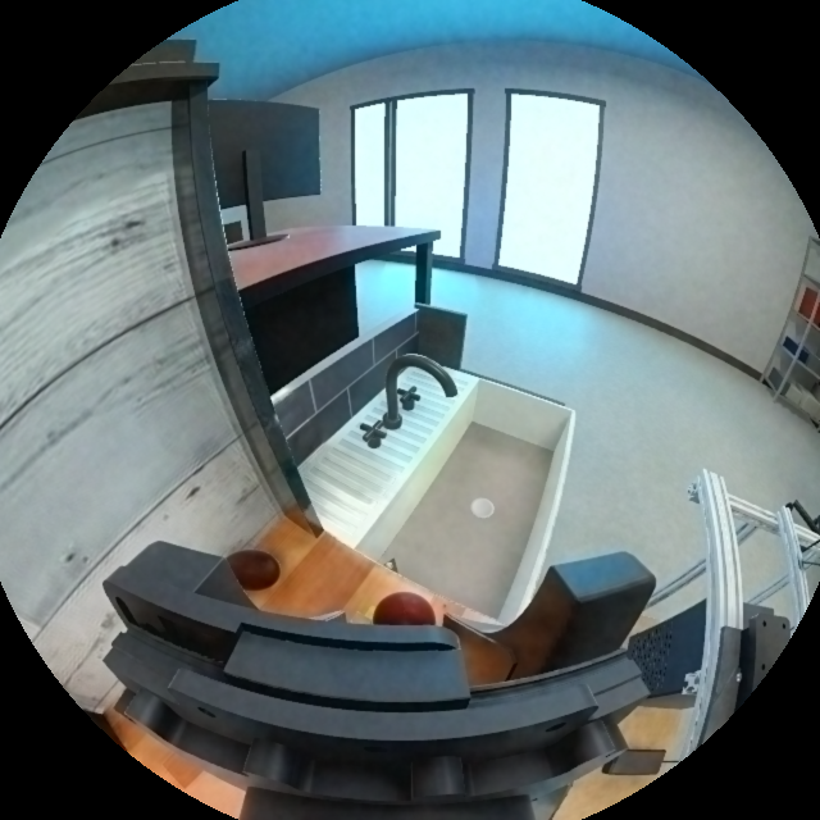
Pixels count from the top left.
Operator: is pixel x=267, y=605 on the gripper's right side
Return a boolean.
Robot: False
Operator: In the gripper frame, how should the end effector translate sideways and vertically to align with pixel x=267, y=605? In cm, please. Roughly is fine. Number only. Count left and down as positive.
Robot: (12, 8)
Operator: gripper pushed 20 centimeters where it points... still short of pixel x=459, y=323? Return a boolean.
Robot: True
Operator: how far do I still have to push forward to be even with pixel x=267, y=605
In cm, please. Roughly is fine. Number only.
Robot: 7
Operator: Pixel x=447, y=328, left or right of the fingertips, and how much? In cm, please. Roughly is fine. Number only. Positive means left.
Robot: -8
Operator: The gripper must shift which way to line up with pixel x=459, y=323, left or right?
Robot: right
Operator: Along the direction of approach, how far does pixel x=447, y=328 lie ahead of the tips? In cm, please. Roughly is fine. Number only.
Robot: 38
